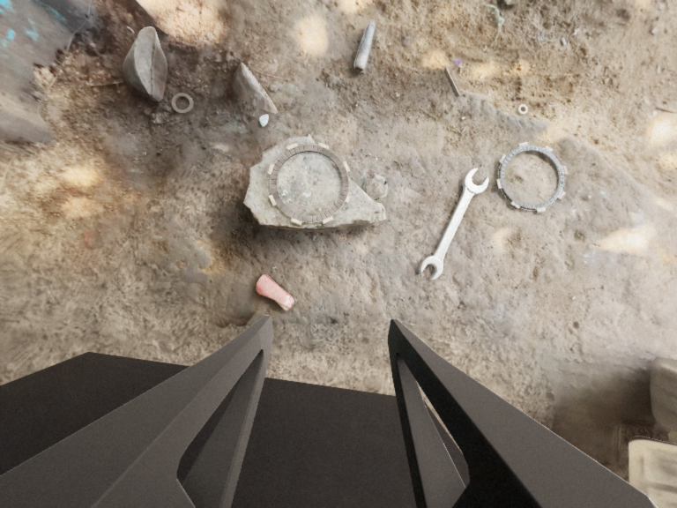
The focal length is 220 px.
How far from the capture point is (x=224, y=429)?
0.253ft

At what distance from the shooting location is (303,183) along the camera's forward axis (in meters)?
0.324

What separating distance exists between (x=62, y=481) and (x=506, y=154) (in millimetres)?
529

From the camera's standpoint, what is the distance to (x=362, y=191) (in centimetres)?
33.2

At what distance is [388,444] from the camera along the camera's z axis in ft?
0.769

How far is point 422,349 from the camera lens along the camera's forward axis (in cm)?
7.5

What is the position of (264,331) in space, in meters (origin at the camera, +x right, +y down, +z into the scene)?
(-0.031, 0.033, 0.094)

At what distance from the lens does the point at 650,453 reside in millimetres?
256

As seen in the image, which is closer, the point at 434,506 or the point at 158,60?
the point at 434,506

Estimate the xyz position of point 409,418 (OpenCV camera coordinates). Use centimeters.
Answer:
(2.6, 6.0, 8.1)

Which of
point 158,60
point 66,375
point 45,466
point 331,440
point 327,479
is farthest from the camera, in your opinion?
point 158,60

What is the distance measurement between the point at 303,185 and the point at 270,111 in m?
0.157

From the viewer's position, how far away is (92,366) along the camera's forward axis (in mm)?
275

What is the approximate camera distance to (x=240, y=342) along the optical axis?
7.6 centimetres

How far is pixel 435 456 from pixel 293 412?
23.4cm

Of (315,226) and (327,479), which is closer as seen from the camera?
(327,479)

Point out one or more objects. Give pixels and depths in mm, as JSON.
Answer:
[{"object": "grey tapered tube", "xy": [368, 41], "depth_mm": 364}, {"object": "grey ring", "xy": [545, 152], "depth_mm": 384}, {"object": "grey flat stone slab", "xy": [364, 208], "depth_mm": 332}, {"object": "grey pointed stone", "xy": [153, 68], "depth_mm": 325}, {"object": "silver open end wrench", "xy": [439, 260], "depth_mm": 373}]

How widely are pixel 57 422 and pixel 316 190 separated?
0.348 metres
